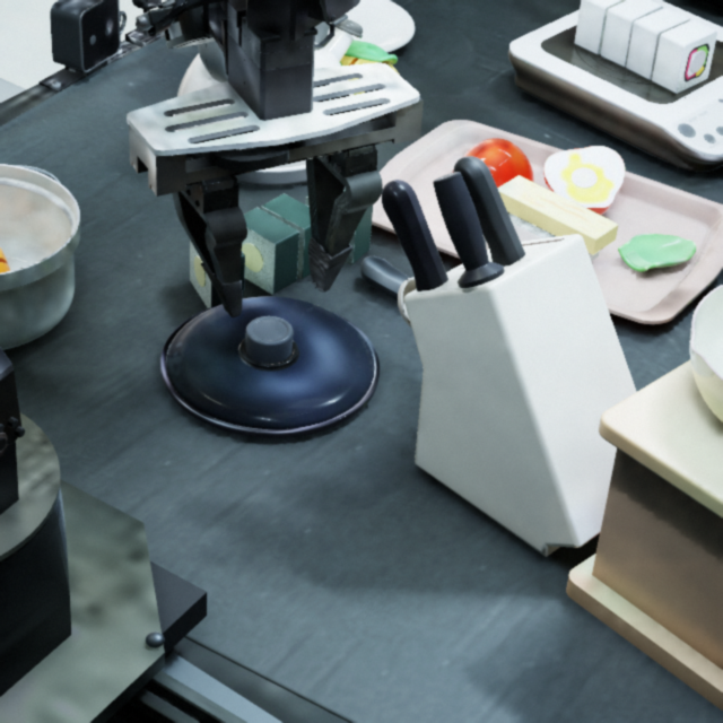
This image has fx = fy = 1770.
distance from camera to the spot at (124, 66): 1.260 meters
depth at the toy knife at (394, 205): 0.857 meters
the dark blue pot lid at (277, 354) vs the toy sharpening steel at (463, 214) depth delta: 0.134 meters
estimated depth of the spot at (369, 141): 0.917 meters
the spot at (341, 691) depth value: 0.810 meters
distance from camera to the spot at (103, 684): 0.757 meters
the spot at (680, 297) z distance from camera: 1.055 meters
